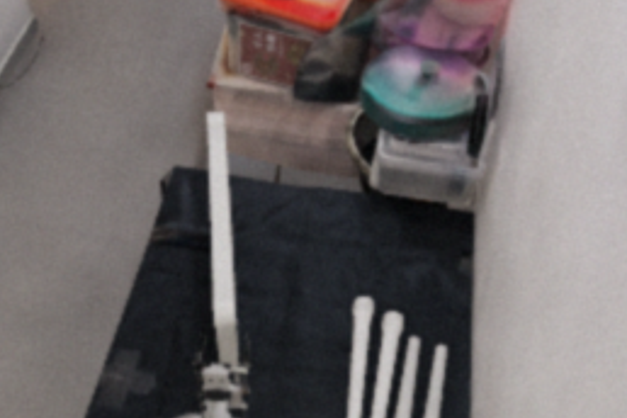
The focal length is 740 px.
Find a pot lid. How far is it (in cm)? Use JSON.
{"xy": [441, 81], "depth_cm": 203.7}
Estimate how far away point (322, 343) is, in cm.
190.2
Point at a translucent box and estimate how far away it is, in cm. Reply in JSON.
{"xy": [409, 176], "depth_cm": 199.5}
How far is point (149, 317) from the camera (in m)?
1.904
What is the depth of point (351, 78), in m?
2.363
